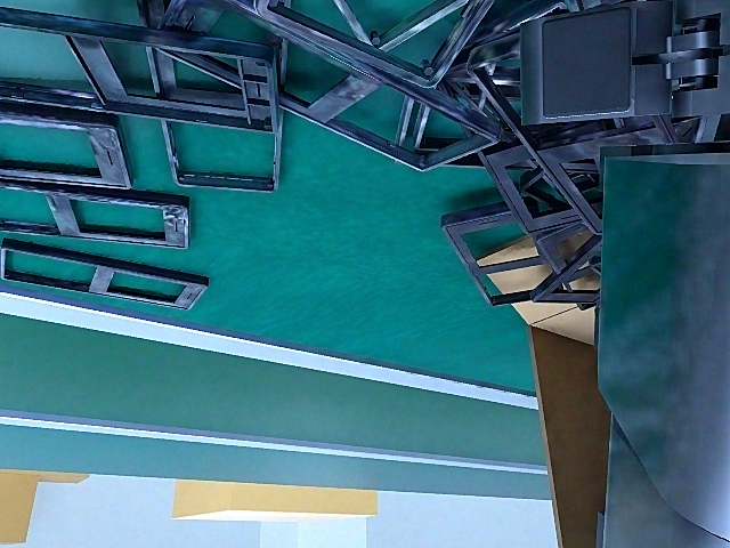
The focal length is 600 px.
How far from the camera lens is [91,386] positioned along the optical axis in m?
0.684

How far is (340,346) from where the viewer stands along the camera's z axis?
1.845 feet

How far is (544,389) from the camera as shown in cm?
48.6

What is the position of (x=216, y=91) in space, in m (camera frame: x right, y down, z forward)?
(-0.062, -0.076, 0.251)

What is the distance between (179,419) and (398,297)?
0.520m

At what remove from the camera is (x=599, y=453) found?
503mm

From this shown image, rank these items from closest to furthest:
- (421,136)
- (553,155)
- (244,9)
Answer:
(244,9) → (553,155) → (421,136)

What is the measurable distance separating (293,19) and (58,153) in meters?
0.201

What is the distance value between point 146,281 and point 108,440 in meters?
0.652

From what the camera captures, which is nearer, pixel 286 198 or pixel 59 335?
pixel 286 198

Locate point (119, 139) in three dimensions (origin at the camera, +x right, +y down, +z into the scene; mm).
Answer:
(-110, -60, 272)

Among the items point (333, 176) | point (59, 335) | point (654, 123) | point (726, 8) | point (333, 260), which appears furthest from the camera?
point (59, 335)

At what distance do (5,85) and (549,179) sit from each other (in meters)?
0.247

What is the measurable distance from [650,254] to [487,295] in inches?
14.83

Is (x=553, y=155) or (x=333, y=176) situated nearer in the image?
(x=553, y=155)

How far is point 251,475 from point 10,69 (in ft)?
4.206

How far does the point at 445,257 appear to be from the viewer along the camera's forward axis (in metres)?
0.399

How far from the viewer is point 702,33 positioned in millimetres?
122

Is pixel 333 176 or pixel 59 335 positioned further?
pixel 59 335

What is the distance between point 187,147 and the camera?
289 mm

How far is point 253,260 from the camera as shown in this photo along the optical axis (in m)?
0.399

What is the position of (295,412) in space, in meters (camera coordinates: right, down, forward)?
(-0.094, 0.189, 0.824)

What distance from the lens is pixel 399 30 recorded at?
0.180m
